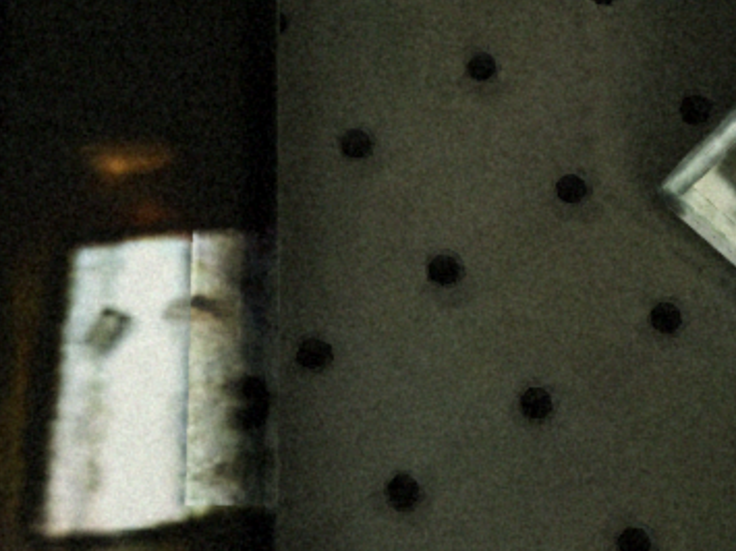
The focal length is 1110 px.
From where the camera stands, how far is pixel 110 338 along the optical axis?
0.14m

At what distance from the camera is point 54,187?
0.484 feet

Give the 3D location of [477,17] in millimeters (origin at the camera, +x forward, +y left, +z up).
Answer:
(192, -18, 44)

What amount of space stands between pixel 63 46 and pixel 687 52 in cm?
10.5

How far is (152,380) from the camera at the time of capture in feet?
0.47

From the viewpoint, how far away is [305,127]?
184 millimetres

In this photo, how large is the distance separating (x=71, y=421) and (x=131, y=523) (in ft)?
0.05

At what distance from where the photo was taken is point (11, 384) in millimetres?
141

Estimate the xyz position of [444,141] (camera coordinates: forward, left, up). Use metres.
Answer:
(0.187, -0.012, 0.022)

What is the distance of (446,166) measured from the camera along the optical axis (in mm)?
186

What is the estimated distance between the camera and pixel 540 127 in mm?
190

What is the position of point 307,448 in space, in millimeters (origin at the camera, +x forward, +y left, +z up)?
(173, 10, -27)

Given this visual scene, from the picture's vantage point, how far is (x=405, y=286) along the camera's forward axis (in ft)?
0.59

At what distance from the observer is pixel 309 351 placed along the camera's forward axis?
7.41 inches
